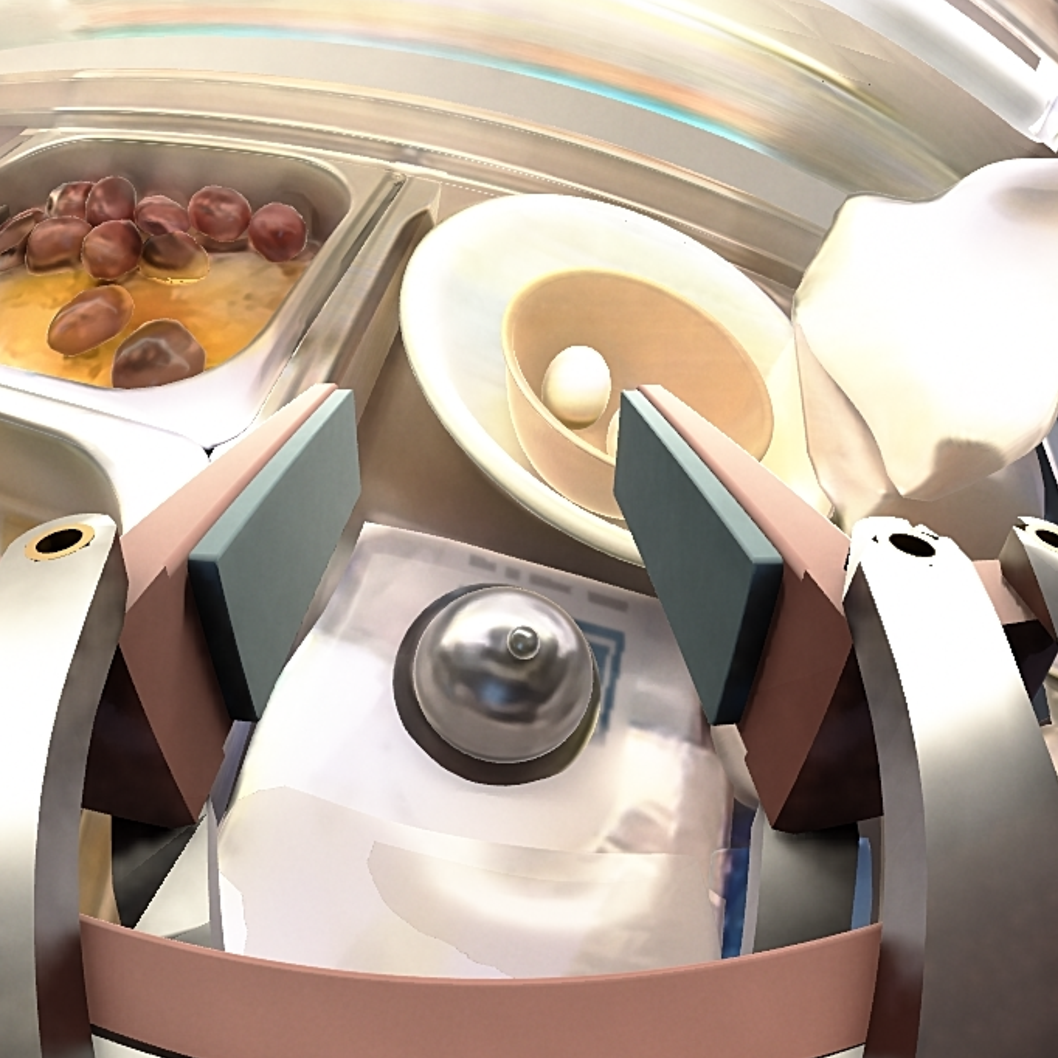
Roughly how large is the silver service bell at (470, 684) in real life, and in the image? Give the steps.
Actual size ≈ 8.3 cm
Endpoints: (392, 684), (600, 684)
Apparent size = 600 - 392 = 208 px
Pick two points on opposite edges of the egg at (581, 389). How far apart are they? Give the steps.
Actual size ≈ 4.0 cm
Endpoints: (552, 360), (603, 411)
Apparent size = sqrt((603 - 552)^2 + (411 - 360)^2) = 72 px
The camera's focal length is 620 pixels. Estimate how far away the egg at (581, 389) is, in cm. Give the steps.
Distance from the camera = focal length * actual size / apparent size = 620 * 4.0 / 72 = 34.4 cm
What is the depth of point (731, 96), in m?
0.253
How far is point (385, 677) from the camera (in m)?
0.233
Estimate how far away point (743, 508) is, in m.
0.058
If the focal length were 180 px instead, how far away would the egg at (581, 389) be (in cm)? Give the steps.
Distance from the camera = focal length * actual size / apparent size = 180 * 4.0 / 72 = 10.0 cm
